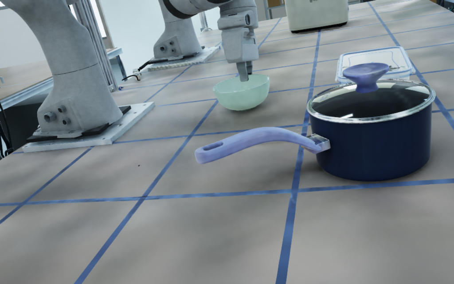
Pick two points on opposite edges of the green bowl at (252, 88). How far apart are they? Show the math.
True size ≈ 12.1 cm
Edge pixels: (216, 97), (269, 88)
Apparent size = √((269 − 216)² + (97 − 88)²) = 54 px
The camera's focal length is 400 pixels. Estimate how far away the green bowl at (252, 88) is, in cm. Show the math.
Distance = focal length × true size ÷ apparent size = 400 × 12.1 ÷ 54 = 89.6 cm
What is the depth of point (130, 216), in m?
0.58
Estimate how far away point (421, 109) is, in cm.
49.4
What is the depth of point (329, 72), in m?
1.06
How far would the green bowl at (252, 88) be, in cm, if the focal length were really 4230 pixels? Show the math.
Distance = focal length × true size ÷ apparent size = 4230 × 12.1 ÷ 54 = 947.8 cm
